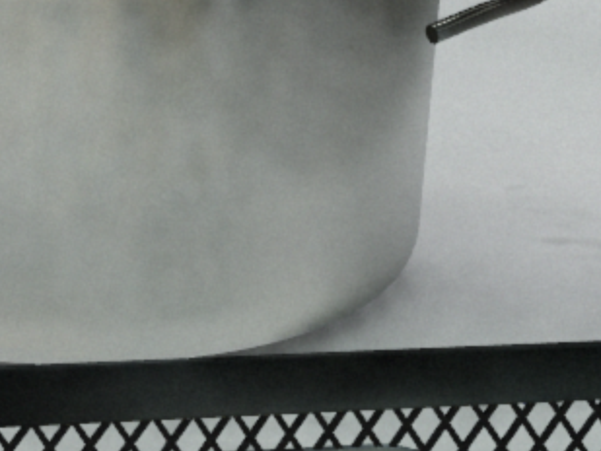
Operator: the camera and the surface at (146, 261) less than 1.2 metres apart? (Y/N)
Robot: Y.
Operator: What's the camera depth reading for the surface at (300, 86) in m? Reply in plain English.
Robot: Depth: 0.622 metres.
Operator: If I'm looking through this camera, how far away is the surface at (566, 352) in m? Reply in plain English.
Robot: Around 0.459 metres.
Operator: How far is the surface at (368, 119) from me, looking through this camera in m? Reply in plain English.
Robot: About 0.635 metres.
Operator: How far into the scene is the surface at (261, 172), counting from the camera in m? Reply in plain English.
Robot: The depth is 0.621 metres.
Operator: In this photo, does the surface at (162, 117) lie less than 0.8 metres from the point the shot was taken from? (Y/N)
Robot: Y.
Operator: Give the depth of the surface at (463, 341) relative to the camera. Use m. Reply in plain English.
Robot: Its depth is about 0.649 metres.
